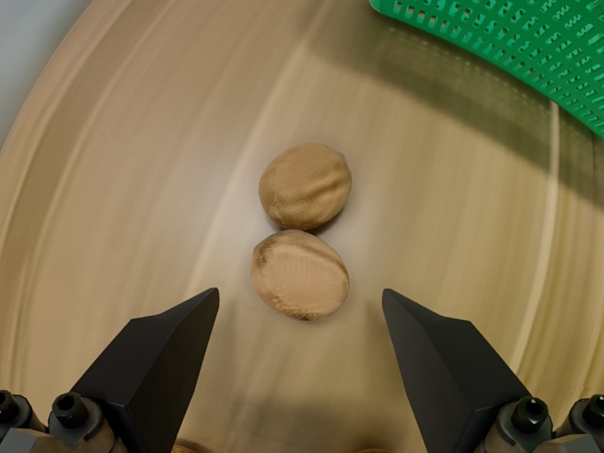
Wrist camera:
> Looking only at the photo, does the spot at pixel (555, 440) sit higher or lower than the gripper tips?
The spot at pixel (555, 440) is lower in the photo.
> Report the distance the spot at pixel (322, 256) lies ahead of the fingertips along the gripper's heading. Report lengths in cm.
0.7 cm more.
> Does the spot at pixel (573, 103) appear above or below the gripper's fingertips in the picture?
The spot at pixel (573, 103) appears above the gripper's fingertips in the picture.
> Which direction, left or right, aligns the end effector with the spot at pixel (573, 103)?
Right, as far as I can tell.
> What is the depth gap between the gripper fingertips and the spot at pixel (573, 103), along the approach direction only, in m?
0.050 m or so.
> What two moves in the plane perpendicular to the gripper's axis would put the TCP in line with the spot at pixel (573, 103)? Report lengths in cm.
Shift 15.8 cm right and 8.1 cm up.
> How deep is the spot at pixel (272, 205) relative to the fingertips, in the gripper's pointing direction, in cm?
Close to 1.6 cm.
